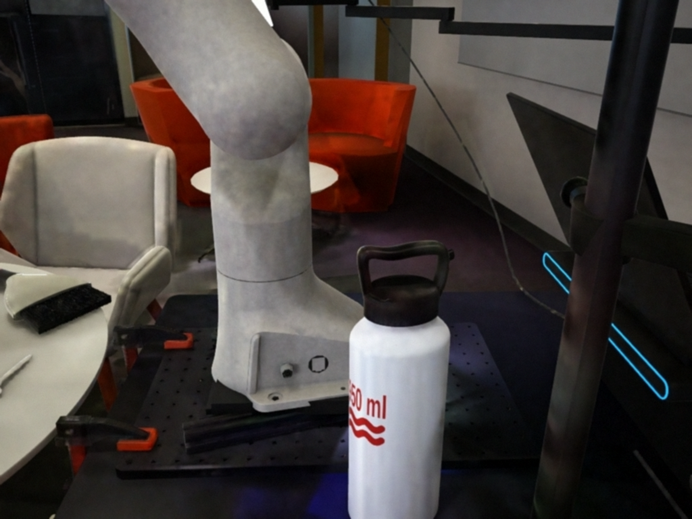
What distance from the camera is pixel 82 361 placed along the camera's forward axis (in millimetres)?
934

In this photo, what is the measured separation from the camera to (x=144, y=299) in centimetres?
170.3

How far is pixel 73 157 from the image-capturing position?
1.94 metres

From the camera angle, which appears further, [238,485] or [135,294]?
[135,294]

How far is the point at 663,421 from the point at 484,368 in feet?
0.73

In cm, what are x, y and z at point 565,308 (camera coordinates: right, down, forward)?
(36.3, 8.1, 101.1)

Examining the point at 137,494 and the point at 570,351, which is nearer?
the point at 570,351

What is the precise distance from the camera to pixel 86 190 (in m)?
1.95

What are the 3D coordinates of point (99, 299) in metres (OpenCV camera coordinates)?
(-0.441, 0.072, 1.090)

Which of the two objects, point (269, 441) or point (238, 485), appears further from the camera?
point (269, 441)

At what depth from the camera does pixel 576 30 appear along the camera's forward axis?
1.08m

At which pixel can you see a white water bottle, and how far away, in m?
[399, 367], 0.512 m

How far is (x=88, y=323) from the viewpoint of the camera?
1044mm

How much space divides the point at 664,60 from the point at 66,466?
1881 mm

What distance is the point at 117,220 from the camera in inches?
76.60

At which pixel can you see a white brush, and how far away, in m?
(76,297), 1.089 m

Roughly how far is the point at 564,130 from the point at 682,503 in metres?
0.40

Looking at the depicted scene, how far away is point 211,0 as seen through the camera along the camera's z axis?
53.8cm

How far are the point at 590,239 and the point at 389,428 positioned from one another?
24.0cm
